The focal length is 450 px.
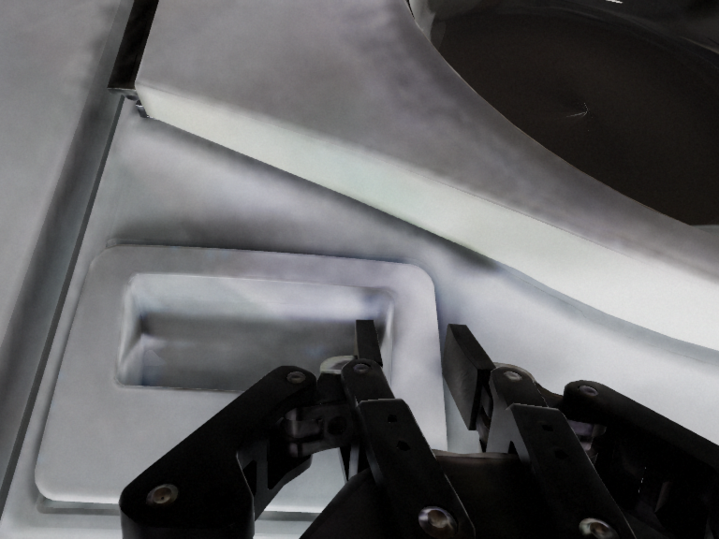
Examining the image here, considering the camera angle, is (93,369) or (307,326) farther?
(307,326)

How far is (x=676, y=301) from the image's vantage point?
0.18m

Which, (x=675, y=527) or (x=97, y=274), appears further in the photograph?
(x=97, y=274)

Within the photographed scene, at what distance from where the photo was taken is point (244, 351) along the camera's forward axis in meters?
0.19

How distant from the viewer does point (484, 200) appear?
0.18 metres

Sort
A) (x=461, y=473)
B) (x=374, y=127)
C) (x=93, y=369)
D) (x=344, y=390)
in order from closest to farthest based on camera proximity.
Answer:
(x=461, y=473) → (x=344, y=390) → (x=93, y=369) → (x=374, y=127)

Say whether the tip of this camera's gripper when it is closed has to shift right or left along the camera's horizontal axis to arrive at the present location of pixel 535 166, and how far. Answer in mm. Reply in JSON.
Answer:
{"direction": "right", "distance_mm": 52}

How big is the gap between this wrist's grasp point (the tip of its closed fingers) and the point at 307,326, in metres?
0.04

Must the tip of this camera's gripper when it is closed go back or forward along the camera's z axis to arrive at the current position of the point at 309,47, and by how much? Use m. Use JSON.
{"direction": "forward", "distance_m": 0.020}

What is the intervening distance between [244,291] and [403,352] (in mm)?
67

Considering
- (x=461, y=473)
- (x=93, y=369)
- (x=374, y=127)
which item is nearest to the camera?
(x=461, y=473)

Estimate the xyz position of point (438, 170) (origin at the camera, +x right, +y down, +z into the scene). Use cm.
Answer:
(3.0, -3.8, 17.6)

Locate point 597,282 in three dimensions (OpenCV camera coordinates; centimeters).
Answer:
(9.4, 0.5, 18.7)

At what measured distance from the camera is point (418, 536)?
69mm

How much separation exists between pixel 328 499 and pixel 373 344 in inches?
2.10

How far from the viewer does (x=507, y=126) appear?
195 millimetres

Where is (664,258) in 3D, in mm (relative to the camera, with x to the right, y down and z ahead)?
(110, -4, 172)

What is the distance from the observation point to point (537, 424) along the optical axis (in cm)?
10.1

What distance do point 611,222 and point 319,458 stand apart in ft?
0.45

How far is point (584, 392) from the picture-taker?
0.12 meters

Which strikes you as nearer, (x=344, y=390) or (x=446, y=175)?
(x=344, y=390)

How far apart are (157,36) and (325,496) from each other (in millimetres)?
206

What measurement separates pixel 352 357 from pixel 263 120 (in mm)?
104

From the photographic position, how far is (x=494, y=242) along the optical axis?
0.633ft

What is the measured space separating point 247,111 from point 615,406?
162mm

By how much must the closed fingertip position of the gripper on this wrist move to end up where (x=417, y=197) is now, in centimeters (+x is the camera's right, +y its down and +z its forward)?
(0.5, -5.9, 1.3)

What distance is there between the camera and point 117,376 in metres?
0.16
